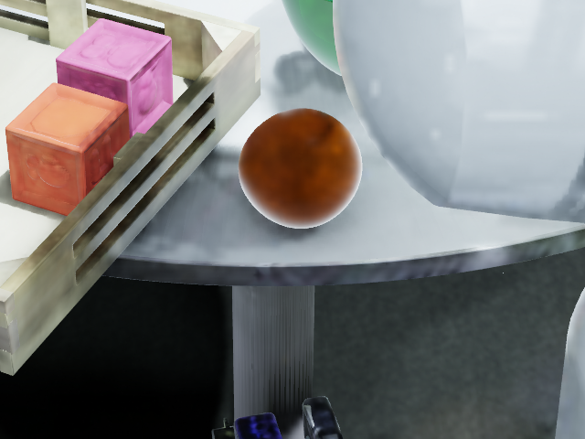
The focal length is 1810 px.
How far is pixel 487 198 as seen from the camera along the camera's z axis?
0.436m

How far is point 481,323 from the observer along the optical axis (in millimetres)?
2125

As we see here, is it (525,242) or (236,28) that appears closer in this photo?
(525,242)

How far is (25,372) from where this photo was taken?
205.6 cm

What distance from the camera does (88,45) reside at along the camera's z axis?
113.8 centimetres

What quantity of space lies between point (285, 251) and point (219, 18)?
0.609ft

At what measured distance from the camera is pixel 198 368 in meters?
2.063

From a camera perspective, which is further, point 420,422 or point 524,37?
point 420,422

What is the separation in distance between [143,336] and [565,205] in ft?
5.547

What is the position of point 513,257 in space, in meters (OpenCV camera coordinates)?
(0.131, 0.023, 1.074)

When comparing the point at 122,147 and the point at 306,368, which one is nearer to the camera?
the point at 122,147

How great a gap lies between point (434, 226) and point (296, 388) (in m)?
0.690

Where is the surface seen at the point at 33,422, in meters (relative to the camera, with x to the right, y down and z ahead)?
(-0.285, 0.223, 1.993)

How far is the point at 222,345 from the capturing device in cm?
209.3

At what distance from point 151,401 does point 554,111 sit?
5.375ft

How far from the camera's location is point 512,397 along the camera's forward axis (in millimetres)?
2027

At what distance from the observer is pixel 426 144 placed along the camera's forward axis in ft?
1.399
